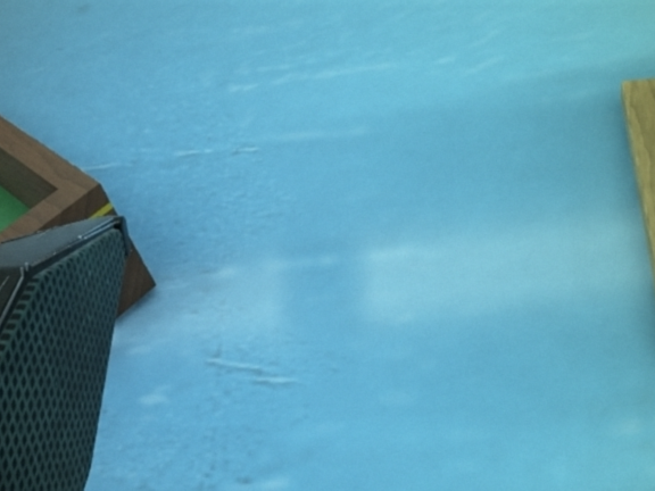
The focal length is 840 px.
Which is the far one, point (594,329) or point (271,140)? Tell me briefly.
Of point (594,329) and point (271,140), the one sitting further away is point (271,140).
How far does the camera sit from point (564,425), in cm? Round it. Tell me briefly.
From the lens, point (564,425) is about 19 cm away.
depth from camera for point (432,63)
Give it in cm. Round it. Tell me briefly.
The distance between the lens and point (432,63) is 30 cm.
